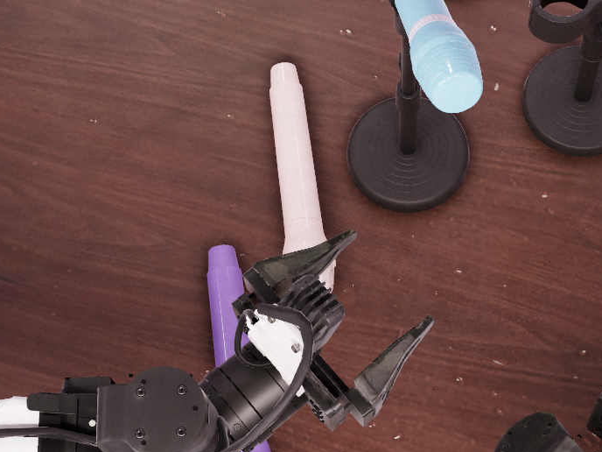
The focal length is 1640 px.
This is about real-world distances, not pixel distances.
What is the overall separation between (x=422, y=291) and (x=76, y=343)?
1.041ft

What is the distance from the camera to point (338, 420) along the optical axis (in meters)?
1.099

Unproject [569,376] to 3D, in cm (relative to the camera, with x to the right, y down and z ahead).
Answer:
(23.8, 13.3, 145.3)

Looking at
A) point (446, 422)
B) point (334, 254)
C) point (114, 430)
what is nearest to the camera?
point (114, 430)

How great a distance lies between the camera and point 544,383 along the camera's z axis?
145.2 centimetres

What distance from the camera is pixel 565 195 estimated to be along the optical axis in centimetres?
151.3

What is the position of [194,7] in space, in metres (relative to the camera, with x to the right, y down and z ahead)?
(-0.105, -0.215, 1.604)

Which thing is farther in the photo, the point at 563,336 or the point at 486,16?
the point at 486,16

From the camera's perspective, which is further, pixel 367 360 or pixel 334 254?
pixel 367 360

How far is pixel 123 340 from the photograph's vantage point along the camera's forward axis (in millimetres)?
1488

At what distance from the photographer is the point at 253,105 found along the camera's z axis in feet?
5.129

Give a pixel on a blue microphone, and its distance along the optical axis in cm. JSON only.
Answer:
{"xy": [446, 57], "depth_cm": 111.7}

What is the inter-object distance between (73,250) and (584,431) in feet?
1.621

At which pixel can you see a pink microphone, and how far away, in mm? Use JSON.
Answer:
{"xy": [300, 161], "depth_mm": 1501}

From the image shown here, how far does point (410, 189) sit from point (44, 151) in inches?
13.86

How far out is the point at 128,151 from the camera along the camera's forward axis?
1554 mm

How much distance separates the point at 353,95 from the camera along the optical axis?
1561 mm

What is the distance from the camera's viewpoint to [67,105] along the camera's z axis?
1.574 meters

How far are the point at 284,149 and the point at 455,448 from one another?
1.026ft
